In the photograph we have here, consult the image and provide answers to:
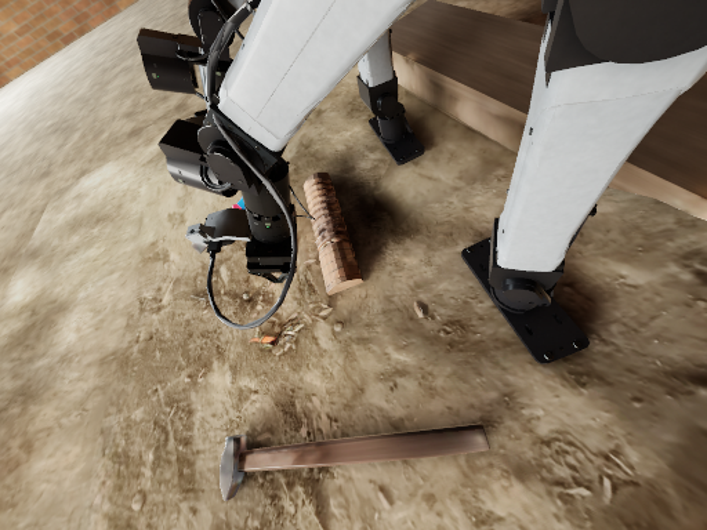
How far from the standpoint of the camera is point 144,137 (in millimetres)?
1137

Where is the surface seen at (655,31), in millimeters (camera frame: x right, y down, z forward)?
(100, -77, 83)

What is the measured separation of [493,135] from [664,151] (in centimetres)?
25.5

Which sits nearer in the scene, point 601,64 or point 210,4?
point 601,64

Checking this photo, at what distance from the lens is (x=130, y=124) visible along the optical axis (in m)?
1.266

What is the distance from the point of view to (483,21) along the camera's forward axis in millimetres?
604

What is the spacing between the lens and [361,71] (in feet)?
1.617

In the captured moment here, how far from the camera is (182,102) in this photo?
3.890 feet

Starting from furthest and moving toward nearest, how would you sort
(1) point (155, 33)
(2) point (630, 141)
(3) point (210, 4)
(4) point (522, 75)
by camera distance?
(4) point (522, 75) → (1) point (155, 33) → (3) point (210, 4) → (2) point (630, 141)

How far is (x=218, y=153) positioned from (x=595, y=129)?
240 mm

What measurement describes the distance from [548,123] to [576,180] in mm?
52

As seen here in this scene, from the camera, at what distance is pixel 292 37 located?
13.2 cm

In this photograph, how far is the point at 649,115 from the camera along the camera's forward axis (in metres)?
0.117

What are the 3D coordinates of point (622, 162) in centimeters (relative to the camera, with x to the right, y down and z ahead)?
(15.6, -6.0, 14.5)

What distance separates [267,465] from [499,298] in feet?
1.382

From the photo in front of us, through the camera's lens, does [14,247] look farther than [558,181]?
Yes

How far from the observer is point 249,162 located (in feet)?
0.665
